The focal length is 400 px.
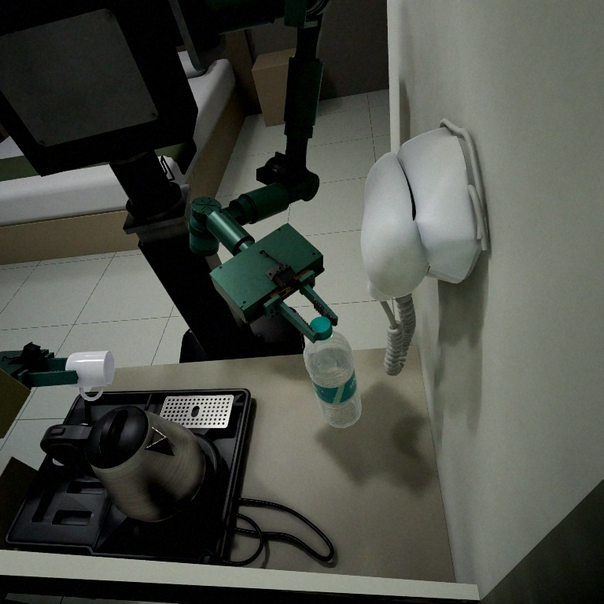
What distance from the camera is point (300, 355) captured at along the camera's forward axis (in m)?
0.89

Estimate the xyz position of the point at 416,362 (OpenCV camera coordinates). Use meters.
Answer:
(0.238, 0.125, 0.825)

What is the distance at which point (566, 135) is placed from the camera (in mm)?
162

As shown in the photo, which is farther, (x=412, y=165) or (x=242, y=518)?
(x=242, y=518)

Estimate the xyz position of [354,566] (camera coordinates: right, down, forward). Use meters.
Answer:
(0.080, 0.403, 0.605)

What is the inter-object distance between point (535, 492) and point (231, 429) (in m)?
0.65

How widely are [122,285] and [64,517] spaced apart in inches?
77.77

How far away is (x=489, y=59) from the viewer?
24.8 cm

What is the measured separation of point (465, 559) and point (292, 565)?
27.8cm

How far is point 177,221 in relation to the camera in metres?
0.91

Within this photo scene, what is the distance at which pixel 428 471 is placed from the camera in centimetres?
67.7

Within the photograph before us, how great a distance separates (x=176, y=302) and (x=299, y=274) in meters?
0.62

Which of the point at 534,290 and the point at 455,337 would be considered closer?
the point at 534,290

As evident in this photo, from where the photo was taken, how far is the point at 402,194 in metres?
0.32

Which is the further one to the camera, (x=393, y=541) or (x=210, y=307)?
(x=210, y=307)

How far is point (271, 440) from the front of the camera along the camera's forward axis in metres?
0.77

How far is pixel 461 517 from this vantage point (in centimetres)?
48.2
